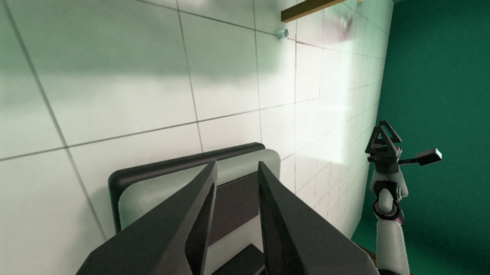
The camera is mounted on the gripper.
What is the lateral distance, with direction, from the gripper tips to point [145, 176]? Close to 215 millimetres left.
Along the gripper's forward direction, how far do the fingertips have left to point [145, 176]? 180 millimetres more.
Point [88, 110] is on the left or the right of the end effector? It's left for point [88, 110].
How big is the sideways gap from the hand to point [117, 179], and which way? About 254 millimetres left.
How far ahead of the fingertips is point [88, 110], measured along the gripper's pointing direction? Approximately 261 millimetres.
depth from camera for point [117, 179] 343 millimetres, roughly.
